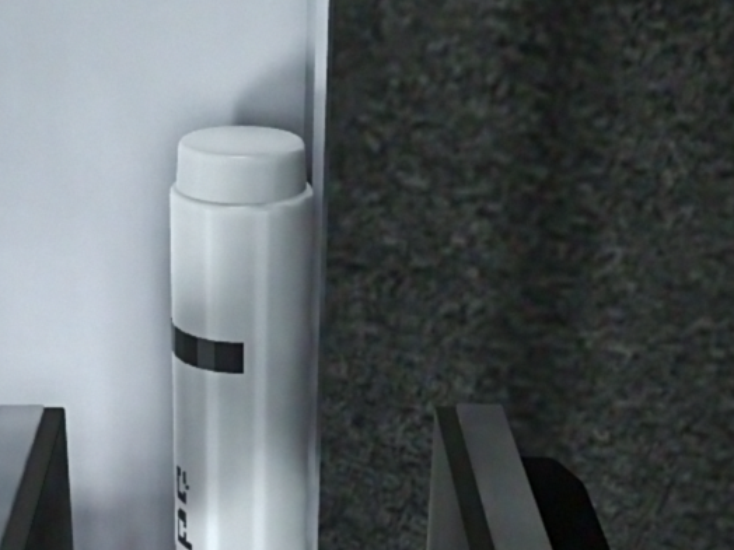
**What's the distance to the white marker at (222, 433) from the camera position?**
148 millimetres

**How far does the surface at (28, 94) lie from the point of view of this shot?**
154 millimetres

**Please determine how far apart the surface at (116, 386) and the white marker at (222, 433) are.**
23 millimetres

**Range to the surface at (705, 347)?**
852 millimetres

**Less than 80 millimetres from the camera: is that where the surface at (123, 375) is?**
no

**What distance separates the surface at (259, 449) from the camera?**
149 millimetres

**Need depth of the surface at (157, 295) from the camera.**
161 millimetres

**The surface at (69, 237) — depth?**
160 millimetres

